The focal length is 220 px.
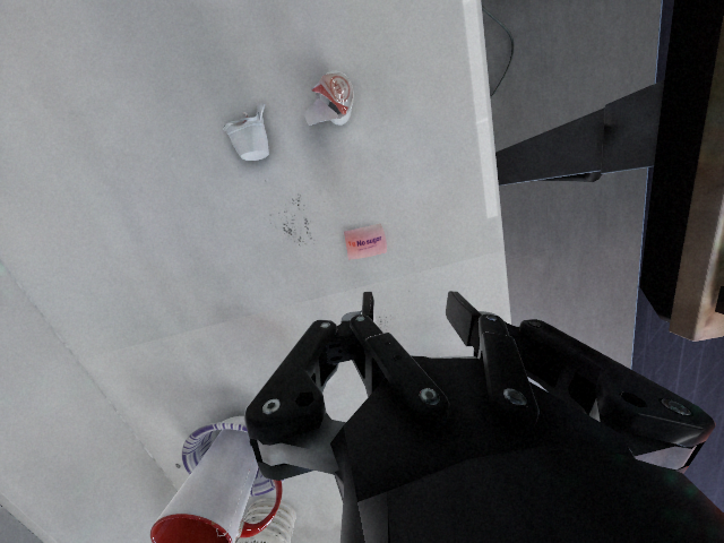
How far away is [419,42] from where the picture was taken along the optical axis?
203 millimetres

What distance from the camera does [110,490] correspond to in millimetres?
309

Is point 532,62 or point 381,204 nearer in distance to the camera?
point 381,204

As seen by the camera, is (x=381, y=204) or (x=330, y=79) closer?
(x=330, y=79)

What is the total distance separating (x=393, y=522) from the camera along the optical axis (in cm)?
3.7

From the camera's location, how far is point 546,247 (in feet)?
3.665

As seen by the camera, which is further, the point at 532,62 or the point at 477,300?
the point at 532,62

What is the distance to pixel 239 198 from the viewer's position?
24.5 cm

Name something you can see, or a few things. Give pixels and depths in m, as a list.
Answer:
- small white cup (255, 139): 0.209 m
- small creamer cup (338, 95): 0.189 m
- pink packet (368, 240): 0.253 m

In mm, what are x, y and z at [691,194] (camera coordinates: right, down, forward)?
(431, -101, 287)

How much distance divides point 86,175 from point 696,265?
29.50 inches

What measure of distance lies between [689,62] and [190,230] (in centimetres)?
62.9

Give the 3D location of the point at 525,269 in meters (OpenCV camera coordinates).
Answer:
(0.859, -0.009, 1.153)

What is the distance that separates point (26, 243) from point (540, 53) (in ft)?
5.064

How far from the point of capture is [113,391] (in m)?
0.326

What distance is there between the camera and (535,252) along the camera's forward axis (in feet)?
3.694

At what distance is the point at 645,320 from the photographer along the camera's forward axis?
4.037 ft

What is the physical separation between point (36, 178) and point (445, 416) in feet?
1.460
